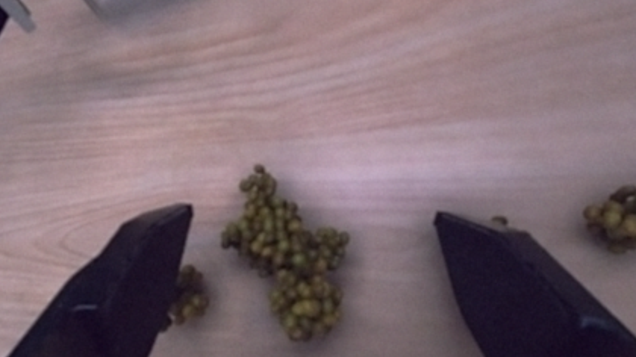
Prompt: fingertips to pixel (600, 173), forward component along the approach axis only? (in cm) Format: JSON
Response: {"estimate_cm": 1.0}

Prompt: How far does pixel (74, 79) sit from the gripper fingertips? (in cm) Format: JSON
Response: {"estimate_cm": 18.1}

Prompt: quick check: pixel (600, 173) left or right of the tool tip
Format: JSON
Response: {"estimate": "right"}

